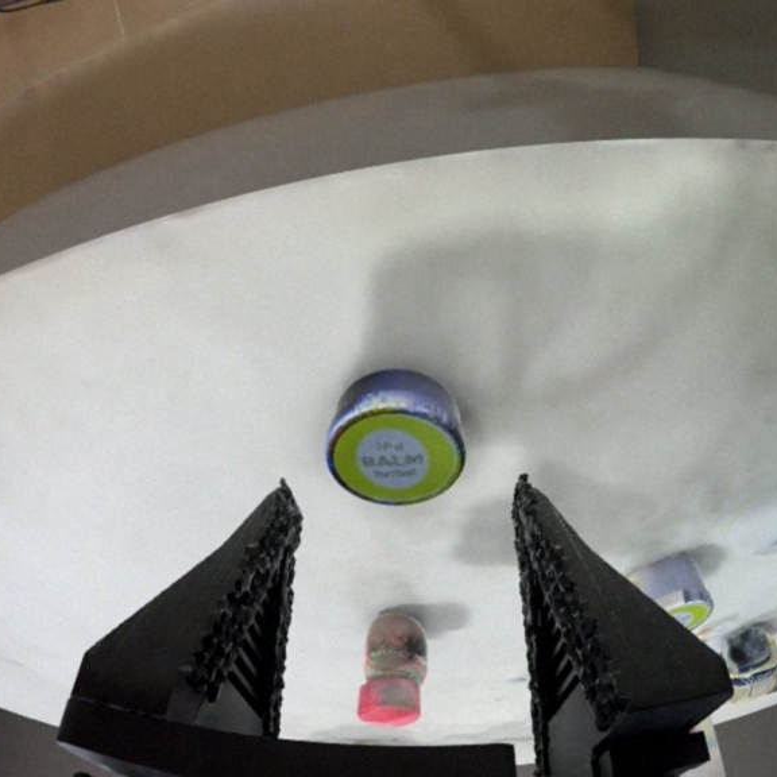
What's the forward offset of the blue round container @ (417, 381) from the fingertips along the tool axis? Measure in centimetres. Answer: 2.1 centimetres.
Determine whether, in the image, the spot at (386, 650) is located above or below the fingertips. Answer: Below.
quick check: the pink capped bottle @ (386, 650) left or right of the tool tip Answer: Left.
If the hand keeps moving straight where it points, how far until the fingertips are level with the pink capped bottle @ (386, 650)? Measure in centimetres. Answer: 0.5 centimetres.
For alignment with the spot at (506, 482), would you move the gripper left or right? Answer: Right.
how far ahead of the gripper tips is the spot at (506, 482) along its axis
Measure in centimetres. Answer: 2.8 centimetres.
